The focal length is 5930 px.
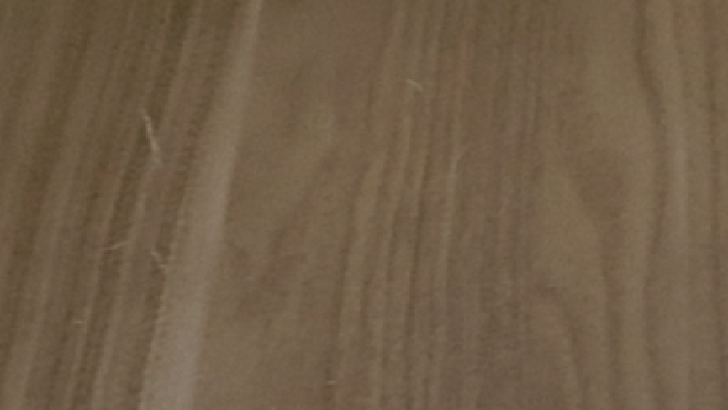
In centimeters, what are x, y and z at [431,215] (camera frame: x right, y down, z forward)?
(1.7, 0.3, 150.4)

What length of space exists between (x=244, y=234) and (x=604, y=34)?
0.13 m

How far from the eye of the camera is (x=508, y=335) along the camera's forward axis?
145.0 cm

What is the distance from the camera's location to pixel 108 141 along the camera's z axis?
5.083ft

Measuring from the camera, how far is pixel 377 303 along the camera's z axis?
1.47 m

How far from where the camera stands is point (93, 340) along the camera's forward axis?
4.797 feet

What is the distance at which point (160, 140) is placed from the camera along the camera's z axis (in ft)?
5.08

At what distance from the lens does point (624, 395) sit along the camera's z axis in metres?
1.42

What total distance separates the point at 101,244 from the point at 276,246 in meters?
0.04

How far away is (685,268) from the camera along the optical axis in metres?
1.47

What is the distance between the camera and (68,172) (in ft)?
5.04

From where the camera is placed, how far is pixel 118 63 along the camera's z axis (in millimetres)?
1587

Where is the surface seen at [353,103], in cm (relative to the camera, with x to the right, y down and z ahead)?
(-0.3, -2.7, 155.8)

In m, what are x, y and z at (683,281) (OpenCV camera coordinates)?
(0.079, 0.019, 1.466)
